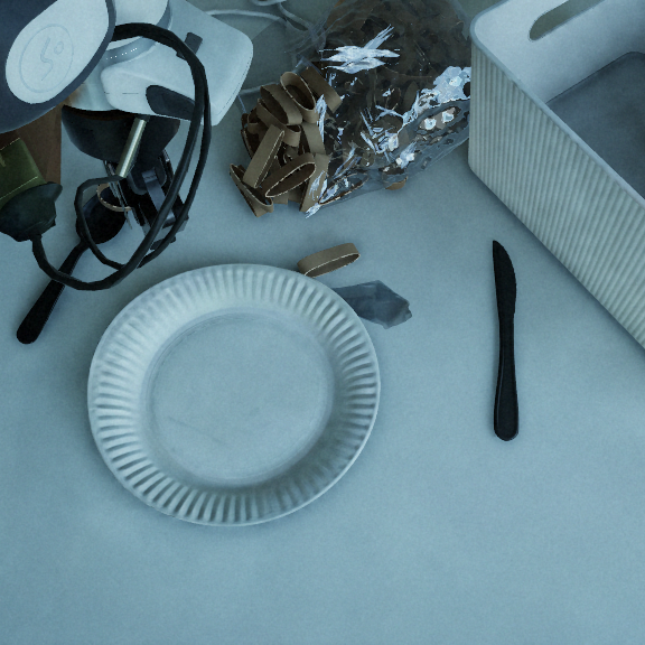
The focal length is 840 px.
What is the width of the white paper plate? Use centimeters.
22.2 cm.
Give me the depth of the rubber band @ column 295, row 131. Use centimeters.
72.2 cm.
